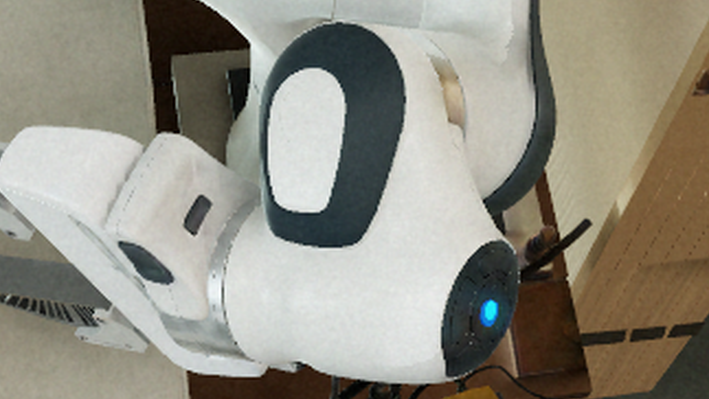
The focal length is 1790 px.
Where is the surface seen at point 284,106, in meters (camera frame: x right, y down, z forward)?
(-0.034, -0.045, 0.874)

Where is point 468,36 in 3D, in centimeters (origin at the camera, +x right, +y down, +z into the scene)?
(6.1, -8.7, 95.5)

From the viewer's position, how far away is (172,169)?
90.3 centimetres

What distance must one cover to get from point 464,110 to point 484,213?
0.056 meters

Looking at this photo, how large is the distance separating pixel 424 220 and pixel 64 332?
0.393m

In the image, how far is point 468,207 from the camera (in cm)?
86.5

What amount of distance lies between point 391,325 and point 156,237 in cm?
12.8

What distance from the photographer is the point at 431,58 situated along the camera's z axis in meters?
0.887

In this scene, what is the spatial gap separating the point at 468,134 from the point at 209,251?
14.4 centimetres

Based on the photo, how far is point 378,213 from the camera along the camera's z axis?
86.0cm

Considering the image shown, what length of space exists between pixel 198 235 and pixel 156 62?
0.622 meters

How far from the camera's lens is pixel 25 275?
1093mm

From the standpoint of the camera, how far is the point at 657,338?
1.851 metres

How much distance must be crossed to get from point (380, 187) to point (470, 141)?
67 millimetres

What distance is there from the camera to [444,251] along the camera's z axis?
84.8 cm

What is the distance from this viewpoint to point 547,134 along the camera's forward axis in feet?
3.143

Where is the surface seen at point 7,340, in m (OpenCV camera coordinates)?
(-0.222, 0.091, 1.166)

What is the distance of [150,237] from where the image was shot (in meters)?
0.892
